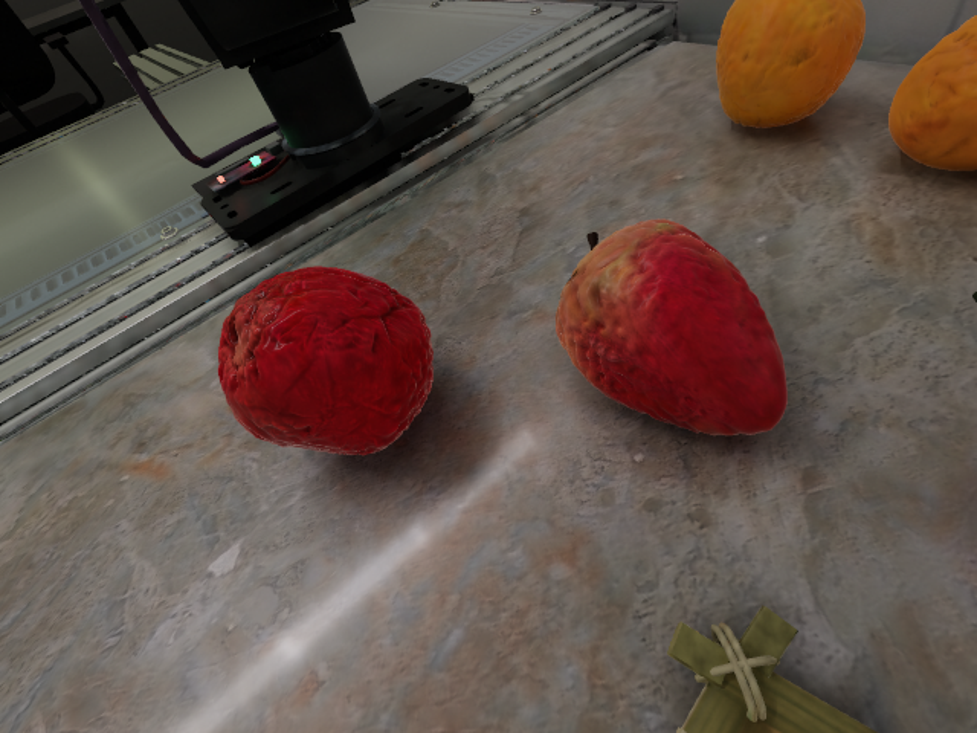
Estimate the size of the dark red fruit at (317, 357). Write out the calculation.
True span ≈ 6.8 cm
Edge pixels: (220, 345), (433, 373)
Span in pixels = √((433 − 220)² + (373 − 345)²) = 215 px
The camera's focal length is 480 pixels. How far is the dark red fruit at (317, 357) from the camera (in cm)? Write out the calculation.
Depth = focal length × true span / span in pixels = 480 × 6.8 / 215 = 15.2 cm
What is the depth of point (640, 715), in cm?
11.5
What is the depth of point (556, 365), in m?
0.190
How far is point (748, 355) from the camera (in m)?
0.130
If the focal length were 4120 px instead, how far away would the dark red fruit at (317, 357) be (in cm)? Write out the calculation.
Depth = focal length × true span / span in pixels = 4120 × 6.8 / 215 = 130.3 cm
